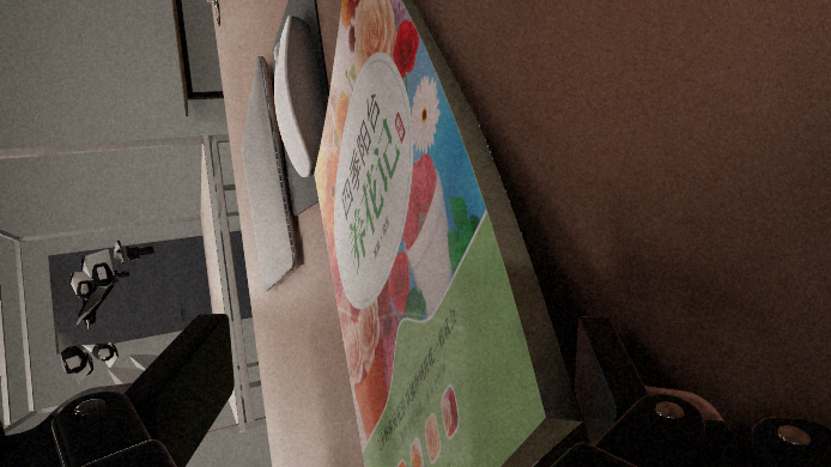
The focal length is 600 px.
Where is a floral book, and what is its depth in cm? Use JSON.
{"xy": [449, 314], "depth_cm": 19.6}
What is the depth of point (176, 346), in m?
0.131
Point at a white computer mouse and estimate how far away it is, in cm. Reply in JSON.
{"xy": [297, 56], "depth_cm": 40.1}
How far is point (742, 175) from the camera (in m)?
0.112
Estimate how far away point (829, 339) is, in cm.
10.0
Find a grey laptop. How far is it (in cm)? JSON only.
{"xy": [270, 153], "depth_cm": 59.1}
